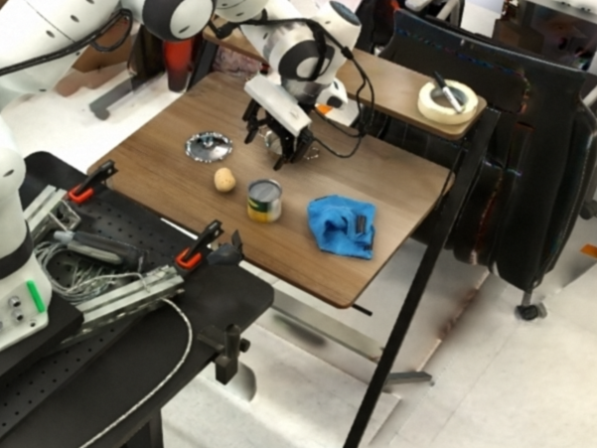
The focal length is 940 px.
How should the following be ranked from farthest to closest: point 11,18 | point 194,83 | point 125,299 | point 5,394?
point 194,83, point 125,299, point 5,394, point 11,18

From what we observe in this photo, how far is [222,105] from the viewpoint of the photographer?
81.35 inches

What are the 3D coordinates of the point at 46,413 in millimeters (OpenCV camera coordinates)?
(-378, 285, 1398)

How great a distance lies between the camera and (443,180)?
75.30 inches

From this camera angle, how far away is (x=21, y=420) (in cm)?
137.7

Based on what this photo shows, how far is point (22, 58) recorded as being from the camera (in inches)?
45.95

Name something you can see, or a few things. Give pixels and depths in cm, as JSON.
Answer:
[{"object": "pot lid", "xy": [201, 145], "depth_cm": 195.9}, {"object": "blue cloth", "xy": [326, 217], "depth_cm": 174.5}, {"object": "corn can", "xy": [262, 213], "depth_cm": 178.4}, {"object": "cream tape roll", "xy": [469, 95], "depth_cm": 187.1}]

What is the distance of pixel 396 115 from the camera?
1863 mm

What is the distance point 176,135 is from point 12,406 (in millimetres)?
772

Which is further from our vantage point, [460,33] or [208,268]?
[460,33]

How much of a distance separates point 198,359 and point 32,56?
1.822 ft

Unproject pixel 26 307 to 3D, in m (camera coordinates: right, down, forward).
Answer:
(-0.411, 0.126, 1.409)

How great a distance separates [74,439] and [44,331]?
0.17 meters

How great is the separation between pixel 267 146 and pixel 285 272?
327 millimetres

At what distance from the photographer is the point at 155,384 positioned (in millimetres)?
1444

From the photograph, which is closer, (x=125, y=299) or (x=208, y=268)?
(x=125, y=299)

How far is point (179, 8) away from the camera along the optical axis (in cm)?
120.2

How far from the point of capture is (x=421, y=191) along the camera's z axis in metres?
1.89
